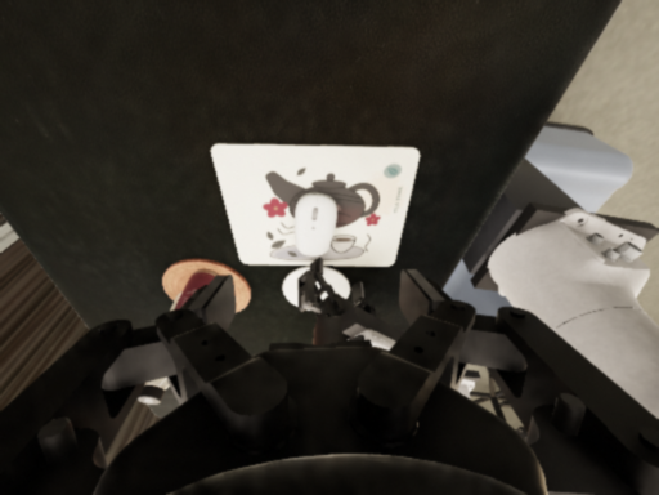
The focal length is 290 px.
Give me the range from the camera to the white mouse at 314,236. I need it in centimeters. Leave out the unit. 40.9
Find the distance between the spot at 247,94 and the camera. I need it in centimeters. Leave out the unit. 31.8
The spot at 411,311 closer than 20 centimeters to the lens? Yes
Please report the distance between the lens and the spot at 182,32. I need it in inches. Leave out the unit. 11.1
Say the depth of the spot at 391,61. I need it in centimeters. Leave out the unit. 29.6
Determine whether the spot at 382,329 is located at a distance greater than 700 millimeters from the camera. No
